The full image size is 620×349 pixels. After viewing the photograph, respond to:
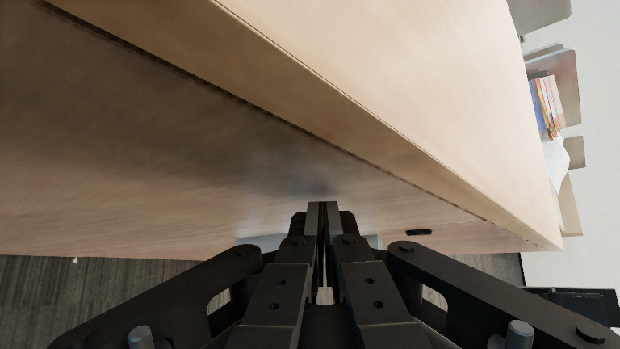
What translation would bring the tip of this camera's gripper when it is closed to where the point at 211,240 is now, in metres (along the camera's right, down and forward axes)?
(-0.117, 0.050, 0.221)

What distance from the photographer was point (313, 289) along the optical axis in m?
0.116

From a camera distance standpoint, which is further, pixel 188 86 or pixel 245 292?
pixel 245 292

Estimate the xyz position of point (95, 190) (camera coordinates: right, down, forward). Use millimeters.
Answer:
(-97, 7, 151)

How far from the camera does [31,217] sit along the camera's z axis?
22.4 cm

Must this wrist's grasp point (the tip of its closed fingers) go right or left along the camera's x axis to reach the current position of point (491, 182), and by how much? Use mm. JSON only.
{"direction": "right", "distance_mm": 89}

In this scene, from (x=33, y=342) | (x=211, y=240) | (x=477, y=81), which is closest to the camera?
(x=477, y=81)

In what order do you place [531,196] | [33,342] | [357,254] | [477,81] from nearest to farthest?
[357,254], [477,81], [531,196], [33,342]

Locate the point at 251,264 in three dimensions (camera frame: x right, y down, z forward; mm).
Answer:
(-18, 28, 105)

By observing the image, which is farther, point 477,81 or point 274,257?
point 477,81

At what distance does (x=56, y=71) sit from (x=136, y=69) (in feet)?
0.050

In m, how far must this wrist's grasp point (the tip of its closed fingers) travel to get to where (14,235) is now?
0.343

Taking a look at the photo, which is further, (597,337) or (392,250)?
(392,250)

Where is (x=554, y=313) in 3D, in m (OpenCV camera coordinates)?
(0.057, 0.032, 0.077)

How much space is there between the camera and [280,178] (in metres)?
0.134

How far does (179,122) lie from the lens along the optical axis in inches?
3.31

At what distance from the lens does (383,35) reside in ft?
0.306

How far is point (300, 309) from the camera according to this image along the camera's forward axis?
7.7 cm

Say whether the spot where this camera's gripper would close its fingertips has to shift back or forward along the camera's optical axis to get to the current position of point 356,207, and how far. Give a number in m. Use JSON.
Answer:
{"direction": "forward", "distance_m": 0.037}

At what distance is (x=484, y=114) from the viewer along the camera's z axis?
19.9 centimetres

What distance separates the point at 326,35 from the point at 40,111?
6.9 cm

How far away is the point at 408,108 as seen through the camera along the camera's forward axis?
0.098 m

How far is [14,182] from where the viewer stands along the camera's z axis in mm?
139

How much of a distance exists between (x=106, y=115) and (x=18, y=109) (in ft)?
0.062

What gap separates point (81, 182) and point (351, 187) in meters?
0.115

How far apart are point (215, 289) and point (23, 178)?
0.100 metres

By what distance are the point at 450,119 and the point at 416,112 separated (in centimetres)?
3.8
